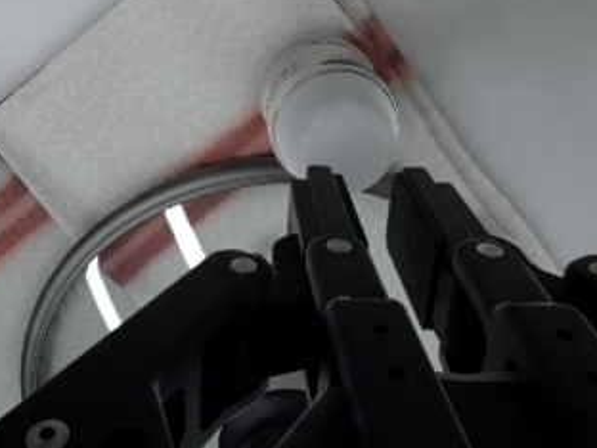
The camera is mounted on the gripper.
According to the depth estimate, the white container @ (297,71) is 220 millimetres from the camera.
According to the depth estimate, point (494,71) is 274 millimetres from the camera.
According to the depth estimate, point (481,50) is 269 millimetres from the camera.
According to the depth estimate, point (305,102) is 206 millimetres from the camera.
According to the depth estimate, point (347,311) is 103 millimetres from the camera.
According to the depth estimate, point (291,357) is 127 millimetres from the camera.
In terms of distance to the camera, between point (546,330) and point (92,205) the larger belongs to point (92,205).
